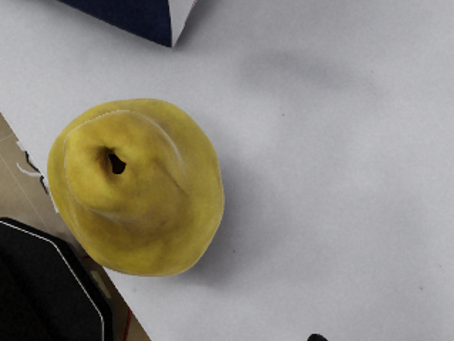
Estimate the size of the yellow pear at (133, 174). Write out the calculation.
True size ≈ 6.0 cm
Edge pixels: (122, 99), (149, 276)
Apparent size = √((149 - 122)² + (276 - 99)²) = 179 px
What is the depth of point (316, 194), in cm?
16.1
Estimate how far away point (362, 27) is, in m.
0.196
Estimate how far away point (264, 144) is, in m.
0.164
